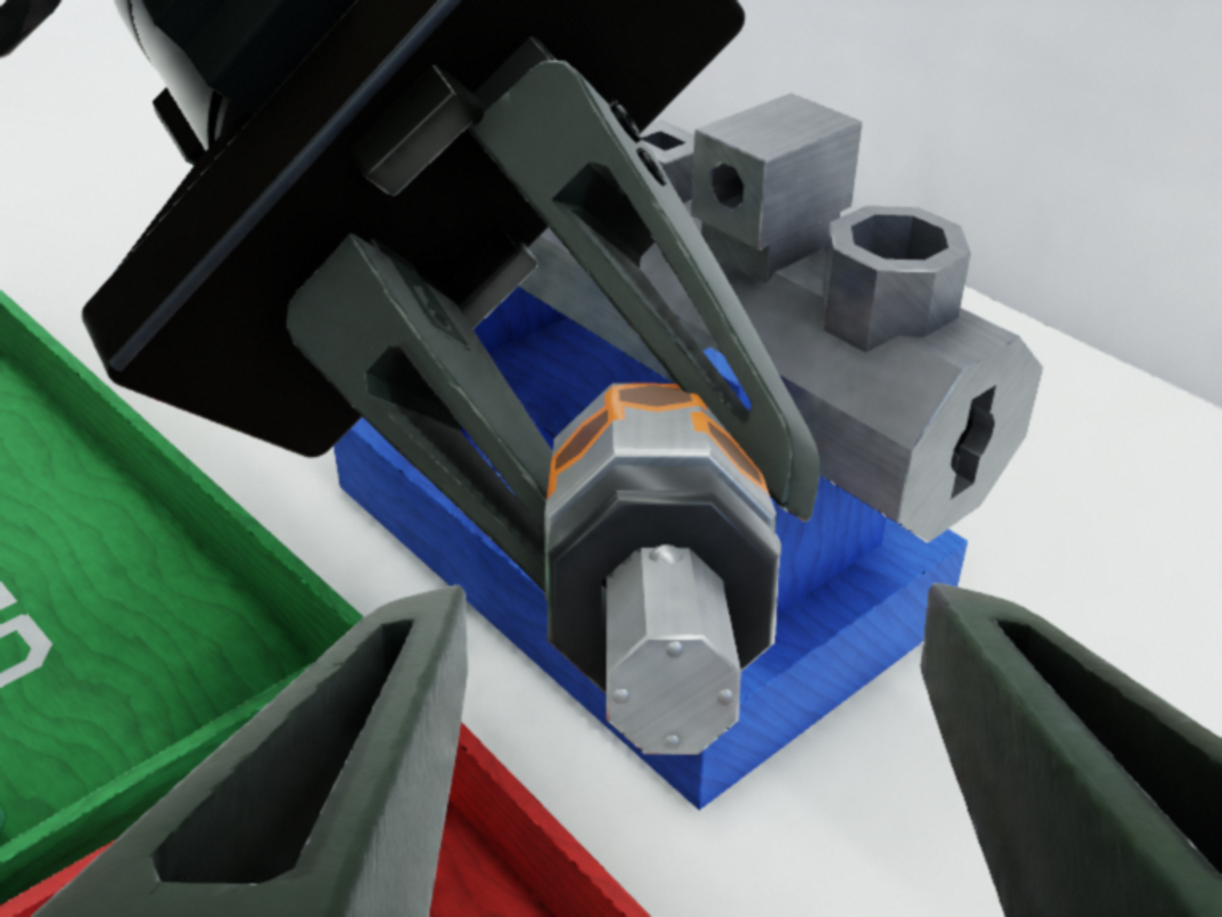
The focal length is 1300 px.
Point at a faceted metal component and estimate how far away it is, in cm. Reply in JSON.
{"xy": [673, 589], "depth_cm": 12.5}
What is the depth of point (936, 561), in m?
0.333
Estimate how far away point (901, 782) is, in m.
0.315
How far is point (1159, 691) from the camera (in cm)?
33.9
